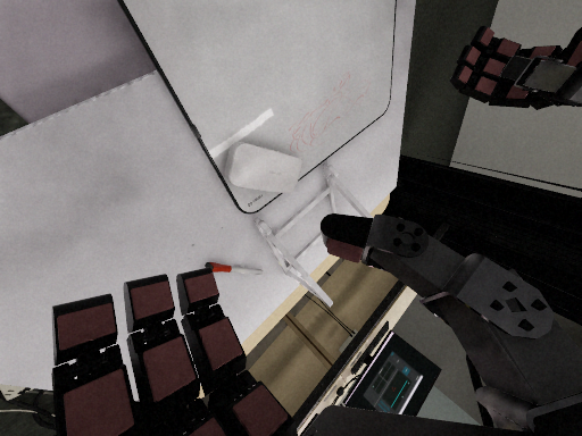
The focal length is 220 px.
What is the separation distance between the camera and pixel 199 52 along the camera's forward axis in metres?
0.218

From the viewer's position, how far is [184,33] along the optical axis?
8.05 inches

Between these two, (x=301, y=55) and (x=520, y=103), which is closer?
(x=301, y=55)

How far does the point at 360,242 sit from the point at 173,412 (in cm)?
15.0

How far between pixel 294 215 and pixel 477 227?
1392 mm

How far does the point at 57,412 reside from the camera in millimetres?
106

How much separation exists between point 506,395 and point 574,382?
23 mm

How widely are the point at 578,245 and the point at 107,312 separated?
2.053m

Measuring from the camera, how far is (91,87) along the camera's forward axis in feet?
0.708

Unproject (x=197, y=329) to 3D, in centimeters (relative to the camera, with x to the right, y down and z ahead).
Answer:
(-6.9, 8.3, 16.3)

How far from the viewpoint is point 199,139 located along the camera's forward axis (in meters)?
0.252

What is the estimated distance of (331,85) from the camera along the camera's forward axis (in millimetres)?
346

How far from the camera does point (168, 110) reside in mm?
227

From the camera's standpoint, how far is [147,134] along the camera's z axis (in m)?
0.224

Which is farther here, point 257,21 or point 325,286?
point 325,286

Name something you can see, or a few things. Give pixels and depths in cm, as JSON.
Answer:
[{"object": "white whiteboard eraser", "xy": [251, 166], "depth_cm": 28.0}, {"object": "white stand", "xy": [329, 175], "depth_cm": 42.6}]

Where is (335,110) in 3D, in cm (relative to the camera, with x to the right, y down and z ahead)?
(7.6, -18.3, 37.6)

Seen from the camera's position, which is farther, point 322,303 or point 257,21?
point 322,303
